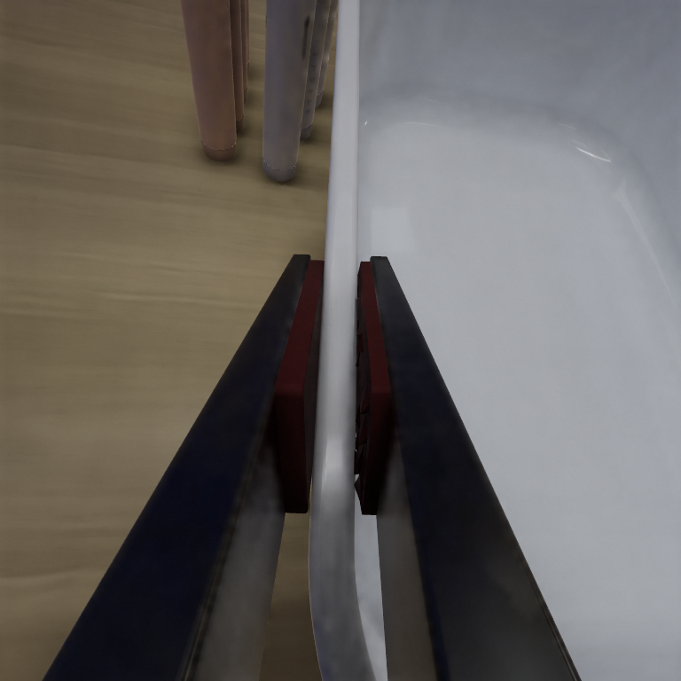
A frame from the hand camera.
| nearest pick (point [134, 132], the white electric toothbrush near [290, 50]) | the white electric toothbrush near [290, 50] |
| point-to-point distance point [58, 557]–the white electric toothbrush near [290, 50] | 26.6 cm |
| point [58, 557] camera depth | 16.5 cm |
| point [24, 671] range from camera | 14.9 cm |
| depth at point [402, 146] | 17.2 cm |
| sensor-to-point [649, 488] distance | 12.3 cm |
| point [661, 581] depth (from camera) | 11.1 cm |
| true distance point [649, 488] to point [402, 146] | 16.4 cm |
